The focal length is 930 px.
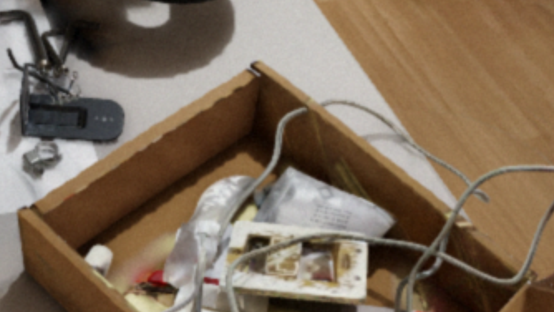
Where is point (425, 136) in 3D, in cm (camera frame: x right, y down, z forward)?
(29.6, -3.8, 185.4)

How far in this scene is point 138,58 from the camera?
2.701ft

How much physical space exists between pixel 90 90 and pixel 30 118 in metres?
0.06

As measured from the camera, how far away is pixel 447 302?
697 mm

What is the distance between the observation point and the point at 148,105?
0.79m

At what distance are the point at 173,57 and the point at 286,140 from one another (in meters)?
0.14

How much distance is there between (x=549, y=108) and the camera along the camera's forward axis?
196.7 cm

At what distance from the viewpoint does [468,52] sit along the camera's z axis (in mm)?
2047

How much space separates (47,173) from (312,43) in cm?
28.1

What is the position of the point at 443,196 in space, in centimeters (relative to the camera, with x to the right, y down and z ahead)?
(13.9, 3.4, 77.1)

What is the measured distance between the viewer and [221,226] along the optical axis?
26.80 inches

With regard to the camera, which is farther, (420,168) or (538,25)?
(538,25)

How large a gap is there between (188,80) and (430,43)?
51.56 inches

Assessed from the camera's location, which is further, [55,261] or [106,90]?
[106,90]

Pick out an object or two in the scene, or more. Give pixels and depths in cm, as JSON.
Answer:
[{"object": "white stained switch plate", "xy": [297, 277], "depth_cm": 65.9}, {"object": "black metal bracket", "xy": [80, 112], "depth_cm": 76.6}]

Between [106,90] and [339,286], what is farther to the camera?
[106,90]

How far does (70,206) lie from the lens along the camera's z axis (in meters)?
0.64

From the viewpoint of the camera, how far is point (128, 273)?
0.67 metres
